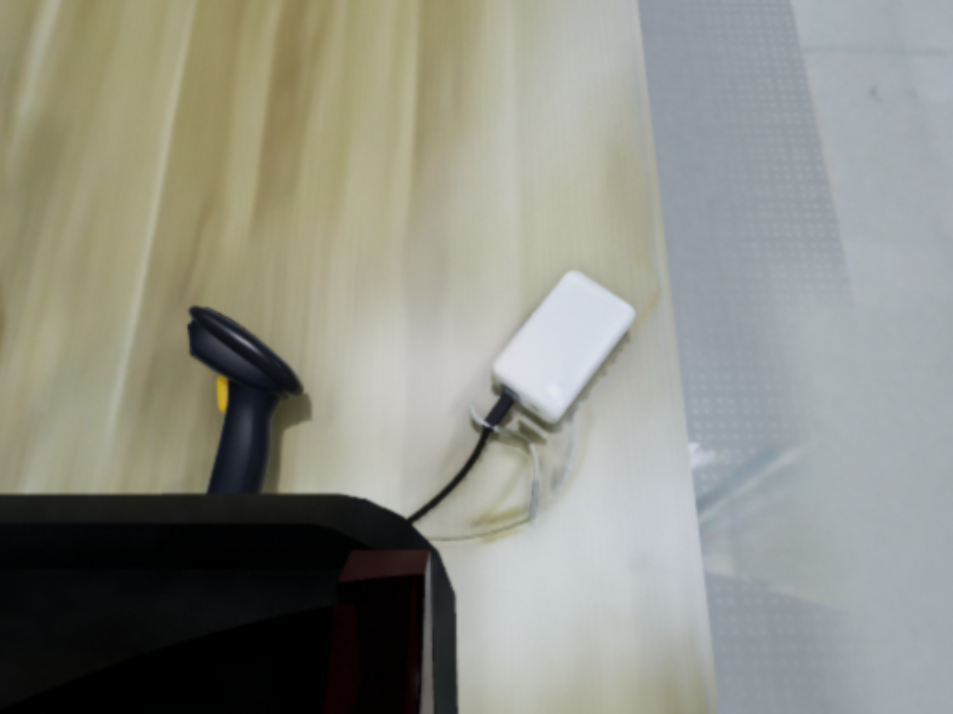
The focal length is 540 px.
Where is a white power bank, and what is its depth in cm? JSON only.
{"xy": [569, 333], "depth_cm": 41.6}
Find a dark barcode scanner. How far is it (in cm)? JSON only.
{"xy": [243, 464], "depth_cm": 36.9}
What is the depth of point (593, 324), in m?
0.418
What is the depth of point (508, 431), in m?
0.406
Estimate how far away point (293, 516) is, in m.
0.019
